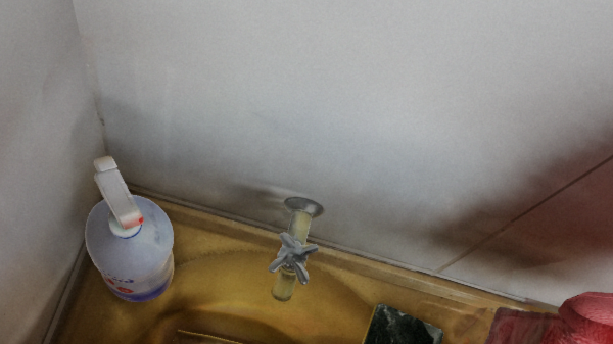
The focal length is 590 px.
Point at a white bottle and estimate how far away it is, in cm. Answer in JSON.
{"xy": [125, 265], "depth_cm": 58.0}
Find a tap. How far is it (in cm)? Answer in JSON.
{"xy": [299, 234], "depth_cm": 68.3}
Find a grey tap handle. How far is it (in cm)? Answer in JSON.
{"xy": [294, 253], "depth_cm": 63.3}
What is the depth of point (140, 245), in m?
0.577
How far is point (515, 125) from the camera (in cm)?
47.8
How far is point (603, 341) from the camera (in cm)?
46.1
